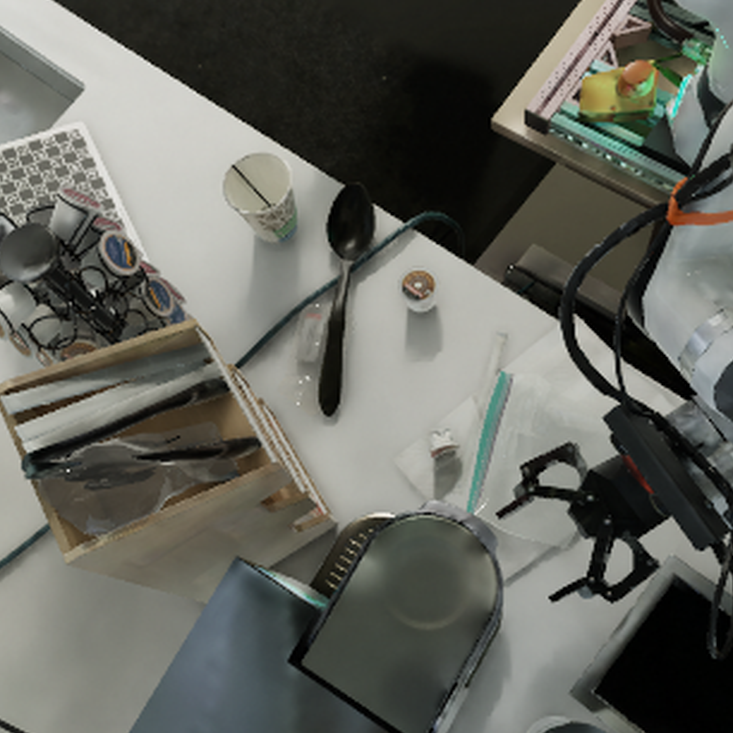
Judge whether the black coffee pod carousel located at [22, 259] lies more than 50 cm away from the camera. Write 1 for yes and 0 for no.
1
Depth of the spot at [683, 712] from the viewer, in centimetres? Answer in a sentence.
That's 117.6 cm.
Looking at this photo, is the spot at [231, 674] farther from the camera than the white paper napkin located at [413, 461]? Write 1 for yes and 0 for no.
0
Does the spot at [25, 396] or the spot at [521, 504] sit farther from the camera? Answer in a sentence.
The spot at [521, 504] lies farther out.
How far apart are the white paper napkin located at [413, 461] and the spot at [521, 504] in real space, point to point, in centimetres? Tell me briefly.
About 19.6 cm.
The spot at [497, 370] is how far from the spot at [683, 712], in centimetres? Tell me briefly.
About 47.1 cm, straight-line.
